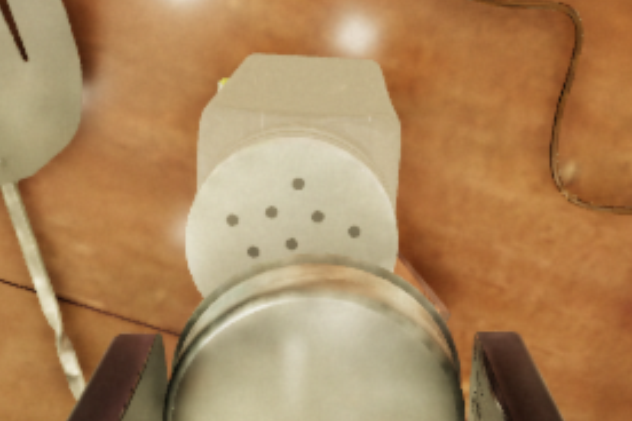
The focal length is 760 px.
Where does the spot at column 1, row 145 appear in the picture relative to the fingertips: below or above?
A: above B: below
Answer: A
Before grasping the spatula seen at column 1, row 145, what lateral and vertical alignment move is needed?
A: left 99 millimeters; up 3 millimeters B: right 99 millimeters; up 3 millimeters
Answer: A
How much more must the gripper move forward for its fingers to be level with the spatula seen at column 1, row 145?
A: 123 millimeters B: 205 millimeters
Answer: A
